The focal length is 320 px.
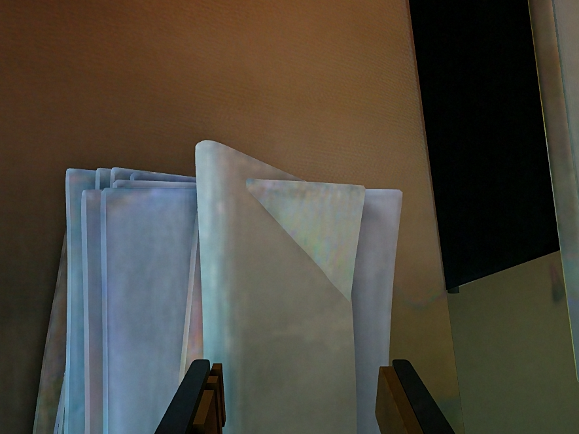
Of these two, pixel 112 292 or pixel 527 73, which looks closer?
pixel 112 292

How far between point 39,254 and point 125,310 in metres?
0.10

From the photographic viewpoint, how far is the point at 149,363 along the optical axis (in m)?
0.11

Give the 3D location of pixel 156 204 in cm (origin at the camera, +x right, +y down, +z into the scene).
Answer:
(-4.5, -0.4, 10.8)

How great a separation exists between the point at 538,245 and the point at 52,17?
817 millimetres

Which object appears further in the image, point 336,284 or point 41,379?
point 41,379

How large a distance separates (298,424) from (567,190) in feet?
1.88

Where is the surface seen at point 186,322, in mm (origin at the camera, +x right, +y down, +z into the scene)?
(-37, 38, 112)

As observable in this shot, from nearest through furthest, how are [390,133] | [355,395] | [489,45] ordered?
[355,395] < [390,133] < [489,45]

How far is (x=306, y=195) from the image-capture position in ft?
0.40

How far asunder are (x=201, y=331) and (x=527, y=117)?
2.667 feet

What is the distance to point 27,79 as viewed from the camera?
17.2 centimetres

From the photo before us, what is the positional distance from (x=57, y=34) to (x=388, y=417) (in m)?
0.24

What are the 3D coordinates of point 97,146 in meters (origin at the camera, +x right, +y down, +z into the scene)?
(-0.110, -0.040, 0.185)

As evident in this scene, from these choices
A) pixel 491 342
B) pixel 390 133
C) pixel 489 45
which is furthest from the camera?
pixel 491 342

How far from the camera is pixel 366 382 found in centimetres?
16.2

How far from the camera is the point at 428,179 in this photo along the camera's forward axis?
0.33 metres

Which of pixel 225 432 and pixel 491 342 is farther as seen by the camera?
pixel 491 342

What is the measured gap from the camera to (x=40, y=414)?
15.6 cm

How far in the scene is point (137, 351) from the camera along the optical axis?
106 millimetres

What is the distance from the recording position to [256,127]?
236 mm

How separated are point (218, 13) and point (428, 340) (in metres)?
0.33

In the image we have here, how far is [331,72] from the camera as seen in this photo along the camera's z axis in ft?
0.91
